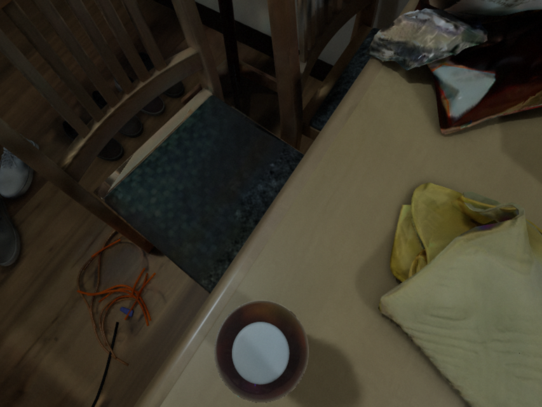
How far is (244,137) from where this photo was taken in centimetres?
81.0

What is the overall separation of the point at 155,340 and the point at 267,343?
104.2 centimetres

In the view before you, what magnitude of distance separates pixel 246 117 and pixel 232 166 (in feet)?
0.516

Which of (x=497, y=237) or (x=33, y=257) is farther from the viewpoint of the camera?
(x=33, y=257)

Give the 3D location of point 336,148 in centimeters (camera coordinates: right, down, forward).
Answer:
(8.9, -7.5, 46.6)

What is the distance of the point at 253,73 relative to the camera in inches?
51.48

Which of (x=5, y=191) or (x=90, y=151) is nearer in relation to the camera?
(x=90, y=151)

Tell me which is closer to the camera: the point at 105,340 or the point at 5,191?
the point at 105,340

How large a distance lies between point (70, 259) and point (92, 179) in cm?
31.0

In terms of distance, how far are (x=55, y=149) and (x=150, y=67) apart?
1.662ft

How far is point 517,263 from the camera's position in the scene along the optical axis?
0.339 m

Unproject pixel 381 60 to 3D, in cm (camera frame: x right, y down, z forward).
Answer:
(16.5, -21.5, 51.4)

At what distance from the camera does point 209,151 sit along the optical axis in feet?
2.598

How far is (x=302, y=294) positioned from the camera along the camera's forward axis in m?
0.393

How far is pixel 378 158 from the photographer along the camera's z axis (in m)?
0.461

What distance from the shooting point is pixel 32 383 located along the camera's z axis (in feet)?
3.396

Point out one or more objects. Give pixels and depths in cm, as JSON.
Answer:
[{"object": "crumpled silver bag", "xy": [440, 31], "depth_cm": 44.6}, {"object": "wooden chair", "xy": [183, 166], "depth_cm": 77.7}]

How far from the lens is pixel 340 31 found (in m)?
1.227
